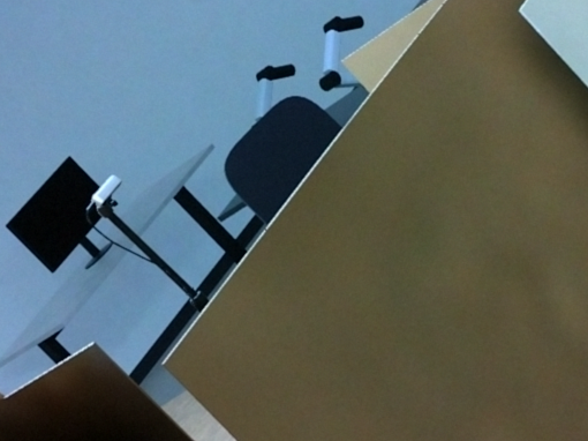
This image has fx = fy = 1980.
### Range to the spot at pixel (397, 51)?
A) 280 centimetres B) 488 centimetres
B

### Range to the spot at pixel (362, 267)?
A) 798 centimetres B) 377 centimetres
B

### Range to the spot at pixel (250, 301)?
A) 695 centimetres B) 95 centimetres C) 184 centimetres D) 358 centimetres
D

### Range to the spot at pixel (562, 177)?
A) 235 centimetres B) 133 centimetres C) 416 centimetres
C

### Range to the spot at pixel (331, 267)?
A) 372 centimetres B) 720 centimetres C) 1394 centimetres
A

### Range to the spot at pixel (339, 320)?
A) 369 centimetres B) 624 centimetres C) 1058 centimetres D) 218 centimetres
A

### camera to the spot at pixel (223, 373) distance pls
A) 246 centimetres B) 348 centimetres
B

